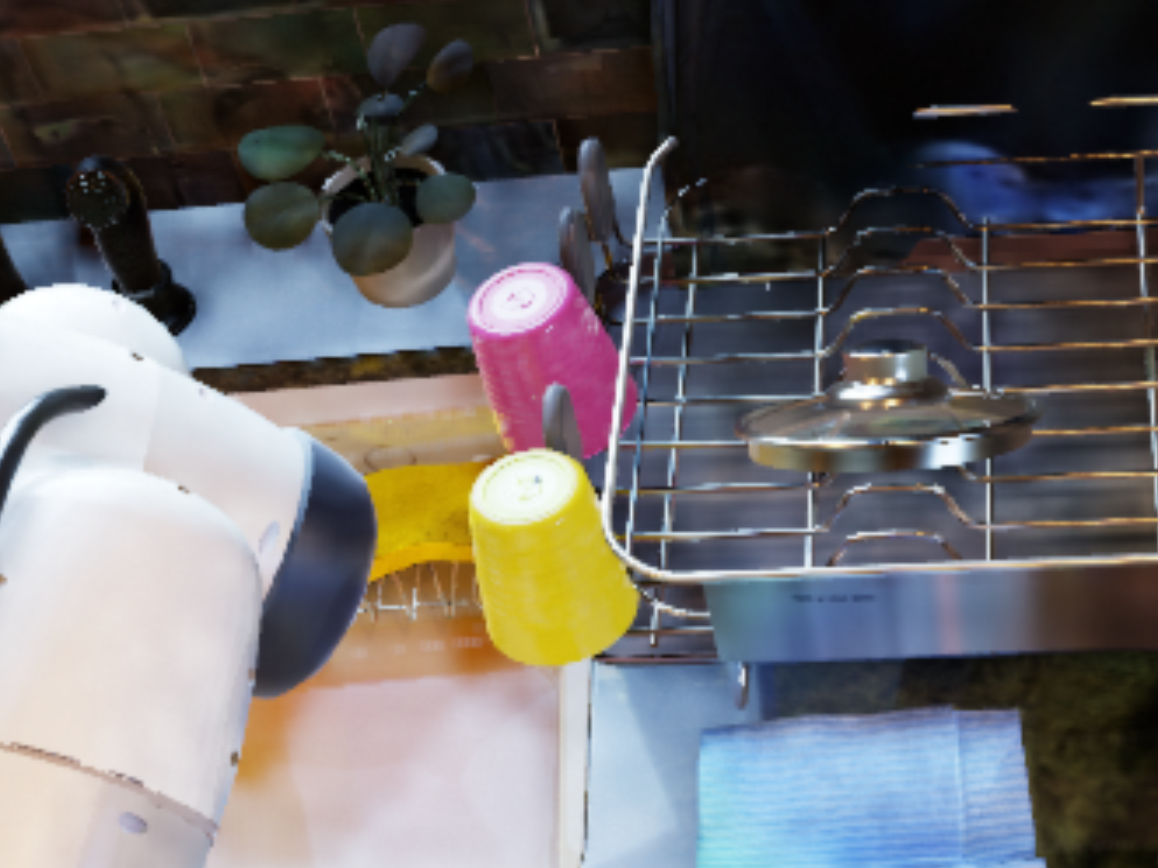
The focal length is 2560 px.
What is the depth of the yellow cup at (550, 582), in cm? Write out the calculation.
Actual size ≈ 10.5 cm
Endpoints: (500, 459), (582, 661)
Apparent size = √((582 - 500)² + (661 - 459)²) = 218 px
Distance from the camera = focal length × actual size / apparent size = 2560 × 10.5 / 218 = 123.3 cm
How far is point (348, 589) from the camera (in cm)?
95.4
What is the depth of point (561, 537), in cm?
119.4
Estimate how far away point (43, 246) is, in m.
1.561
